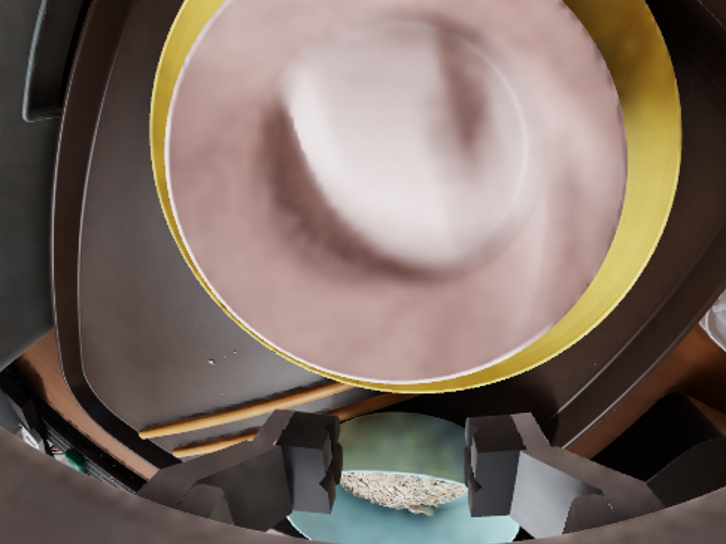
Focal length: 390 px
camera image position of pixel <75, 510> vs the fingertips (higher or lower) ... Lower.
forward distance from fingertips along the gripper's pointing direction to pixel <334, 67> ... 4.2 centimetres.
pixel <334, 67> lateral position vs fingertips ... Left 2.4 centimetres.
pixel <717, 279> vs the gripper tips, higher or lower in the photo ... Higher.
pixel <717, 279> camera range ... 13.2 centimetres.
